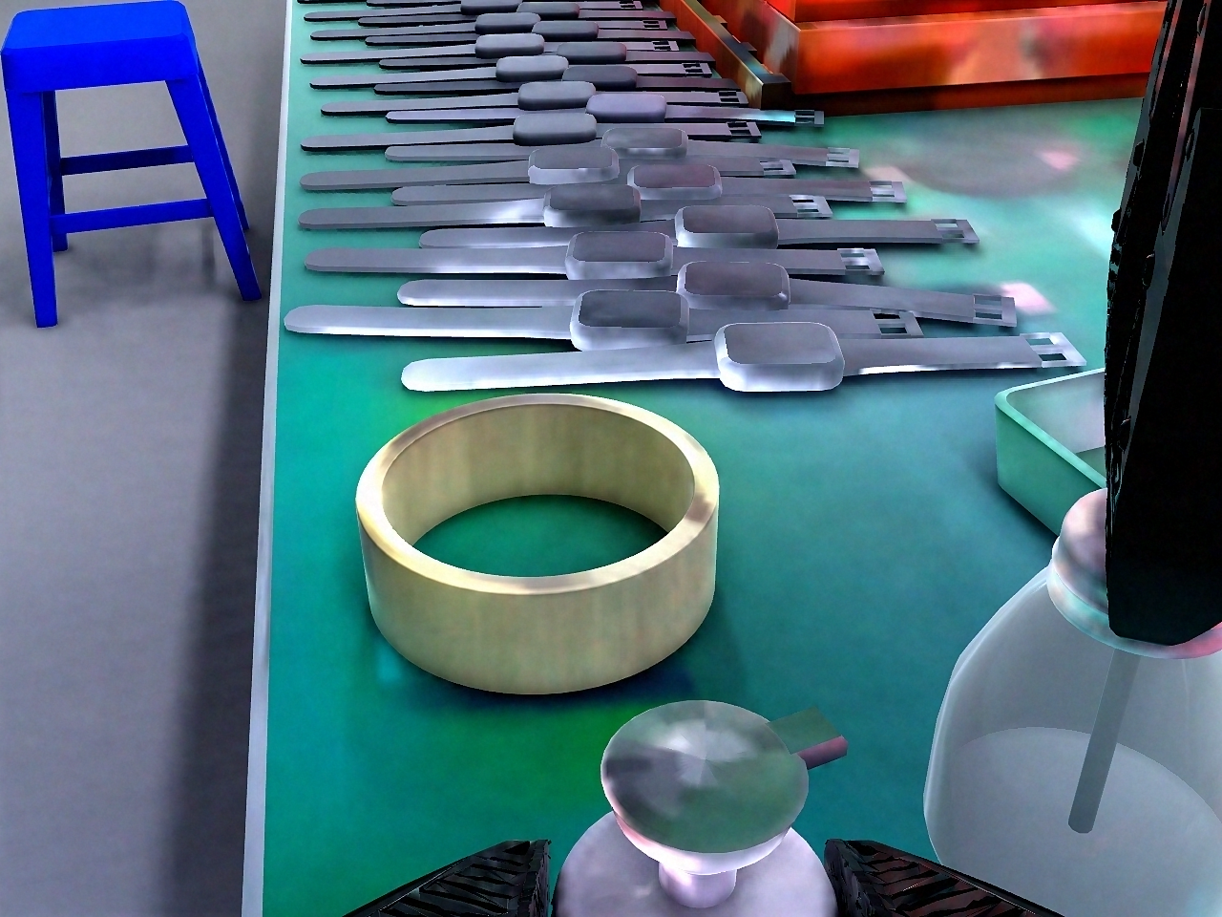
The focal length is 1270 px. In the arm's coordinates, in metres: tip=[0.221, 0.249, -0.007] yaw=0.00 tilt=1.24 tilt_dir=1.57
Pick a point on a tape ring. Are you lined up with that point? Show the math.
Tape ring: pixel (477, 452)
Going straight down, the gripper lands at: (685, 899)
Gap right in the image: about -0.050 m
Gap up in the image: about 0.209 m
Image right, in the arm's axes = (cos(yaw), sin(yaw)) = (cos(0.00), sin(0.00)) = (1.000, 0.000)
Image up, in the arm's axes = (-sin(yaw), cos(yaw)) = (0.000, 1.000)
Move = gap right * image right + gap up * image up = -0.050 * (1.000, 0.000) + 0.209 * (0.000, 1.000) = (-0.050, 0.209) m
New position = tip + move = (0.221, 0.249) + (-0.050, 0.209) = (0.171, 0.458) m
Distance to move = sqrt((-0.050)^2 + 0.209^2) = 0.215 m
Lined up (within 0.02 m)? 0.215 >= 0.02, so no
